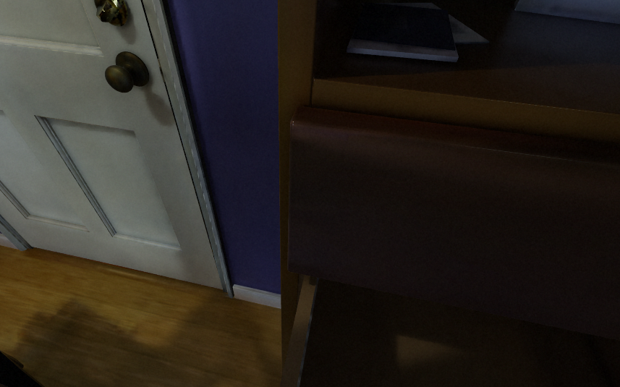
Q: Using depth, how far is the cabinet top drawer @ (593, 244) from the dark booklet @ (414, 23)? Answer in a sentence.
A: The straight-line distance between the cabinet top drawer @ (593, 244) and the dark booklet @ (414, 23) is 0.145 m.
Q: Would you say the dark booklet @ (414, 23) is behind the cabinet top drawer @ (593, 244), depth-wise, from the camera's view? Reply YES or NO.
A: YES
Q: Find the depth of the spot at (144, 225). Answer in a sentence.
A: Measured from the camera, the spot at (144, 225) is 1.019 m away.
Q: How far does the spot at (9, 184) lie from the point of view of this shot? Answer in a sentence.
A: The spot at (9, 184) appears at a camera distance of 0.996 m.
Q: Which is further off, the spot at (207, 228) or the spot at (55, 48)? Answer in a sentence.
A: Of the spot at (207, 228) and the spot at (55, 48), the one sitting further away is the spot at (207, 228).
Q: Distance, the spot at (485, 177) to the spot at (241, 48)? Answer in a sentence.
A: The segment joining the spot at (485, 177) and the spot at (241, 48) has a length of 0.511 m.
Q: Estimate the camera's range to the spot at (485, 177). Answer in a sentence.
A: The distance between the lens and the spot at (485, 177) is 0.130 m.
